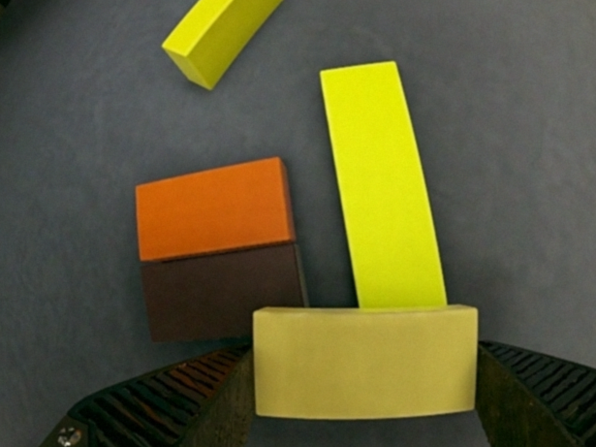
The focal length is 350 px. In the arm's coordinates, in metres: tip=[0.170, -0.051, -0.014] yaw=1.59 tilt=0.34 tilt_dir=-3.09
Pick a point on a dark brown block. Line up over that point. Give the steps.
Dark brown block: at (199, 296)
Where the gripper would land: (361, 332)
Error right in the picture ≈ -0.055 m
Error up in the picture ≈ 0.012 m
Picture right, in the arm's axes = (cos(yaw), sin(yaw)) = (cos(1.59), sin(1.59)) = (-0.019, 1.000)
Picture up, in the arm's axes = (-sin(yaw), cos(yaw)) = (-1.000, -0.019)
Move = error right · picture right + error up · picture up = -0.055 · (-0.019, 1.000) + 0.012 · (-1.000, -0.019) = (-0.011, -0.055) m
Goal = tip + move = (0.170, -0.051) + (-0.011, -0.055) = (0.159, -0.106) m
Length of the move = √((-0.011)² + (-0.055)²) = 0.056 m
Already lined up (within 0.02 m)? 0.056 ≥ 0.02, so no
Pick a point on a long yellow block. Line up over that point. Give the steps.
Long yellow block: at (381, 185)
Where the gripper would land: (361, 332)
Error right in the picture ≈ 0.007 m
Error up in the picture ≈ 0.050 m
Picture right, in the arm's axes = (cos(yaw), sin(yaw)) = (cos(1.59), sin(1.59)) = (-0.019, 1.000)
Picture up, in the arm's axes = (-sin(yaw), cos(yaw)) = (-1.000, -0.019)
Move = error right · picture right + error up · picture up = 0.007 · (-0.019, 1.000) + 0.050 · (-1.000, -0.019) = (-0.050, 0.006) m
Goal = tip + move = (0.170, -0.051) + (-0.050, 0.006) = (0.120, -0.045) m
Length of the move = √((-0.050)² + 0.006²) = 0.050 m
Already lined up (within 0.02 m)? 0.050 ≥ 0.02, so no
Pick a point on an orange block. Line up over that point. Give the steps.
Orange block: at (247, 192)
Where the gripper would land: (361, 332)
Error right in the picture ≈ -0.038 m
Error up in the picture ≈ 0.048 m
Picture right, in the arm's axes = (cos(yaw), sin(yaw)) = (cos(1.59), sin(1.59)) = (-0.019, 1.000)
Picture up, in the arm's axes = (-sin(yaw), cos(yaw)) = (-1.000, -0.019)
Move = error right · picture right + error up · picture up = -0.038 · (-0.019, 1.000) + 0.048 · (-1.000, -0.019) = (-0.047, -0.039) m
Goal = tip + move = (0.170, -0.051) + (-0.047, -0.039) = (0.123, -0.090) m
Length of the move = √((-0.047)² + (-0.039)²) = 0.061 m
Already lined up (within 0.02 m)? 0.061 ≥ 0.02, so no
